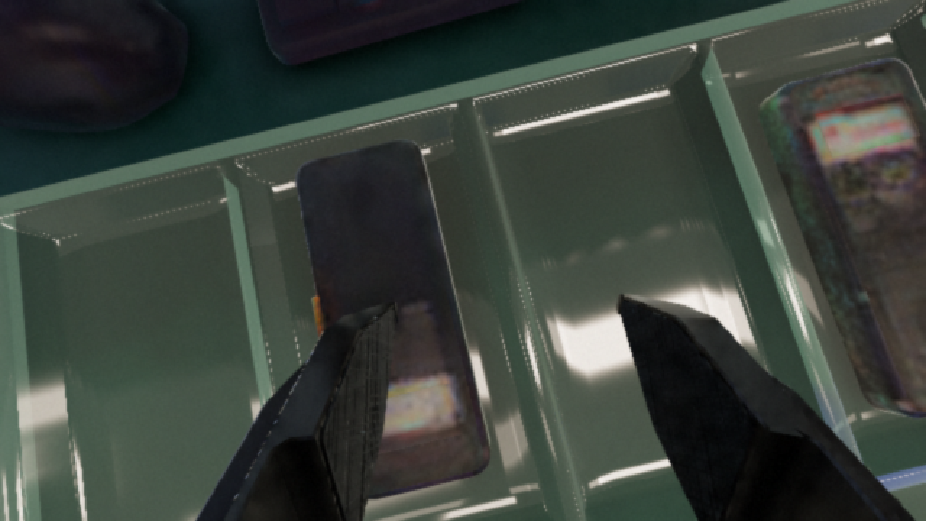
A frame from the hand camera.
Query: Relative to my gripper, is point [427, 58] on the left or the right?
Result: Left, judging by the image.
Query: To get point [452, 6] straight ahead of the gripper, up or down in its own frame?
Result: Move up.
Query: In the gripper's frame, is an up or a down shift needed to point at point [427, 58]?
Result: You'd move up.
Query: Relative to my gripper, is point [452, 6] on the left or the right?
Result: Left, judging by the image.
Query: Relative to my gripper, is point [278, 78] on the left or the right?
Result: Left, judging by the image.
